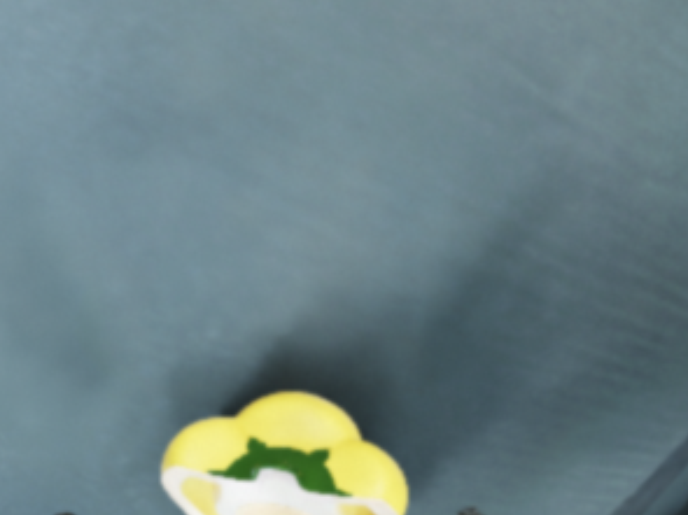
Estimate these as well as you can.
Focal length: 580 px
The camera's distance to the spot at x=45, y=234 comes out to 0.11 m.
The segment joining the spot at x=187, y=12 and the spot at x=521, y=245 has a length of 0.08 m.
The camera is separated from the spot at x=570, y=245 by 0.12 m.
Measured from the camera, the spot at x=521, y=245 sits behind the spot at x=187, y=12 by 0.03 m.
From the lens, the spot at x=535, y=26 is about 0.10 m away.
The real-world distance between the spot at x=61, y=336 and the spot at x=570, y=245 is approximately 0.11 m.
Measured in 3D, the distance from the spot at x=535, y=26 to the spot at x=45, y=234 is 0.11 m.
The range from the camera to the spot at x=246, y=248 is 0.11 m.
